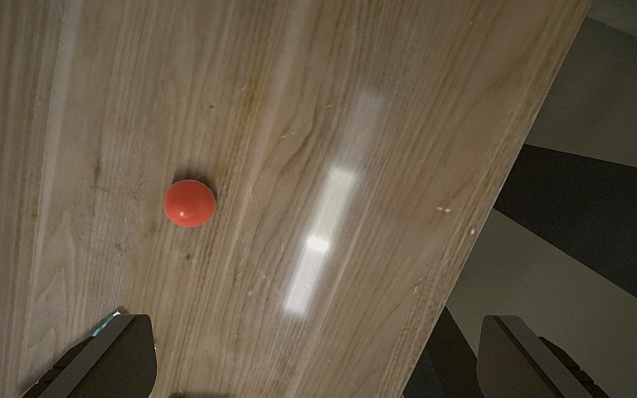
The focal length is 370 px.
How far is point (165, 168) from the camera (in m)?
0.331
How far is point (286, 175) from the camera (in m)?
0.331
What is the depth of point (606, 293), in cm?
131.2
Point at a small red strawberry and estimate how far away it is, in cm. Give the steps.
Location: (185, 211)
Edge pixels: (163, 203), (215, 203)
Size in pixels = 215 - 163 = 52 px
Actual size ≈ 4.2 cm
Distance = focal length · actual size / size in pixels = 370 · 4.2 / 52 = 29.9 cm
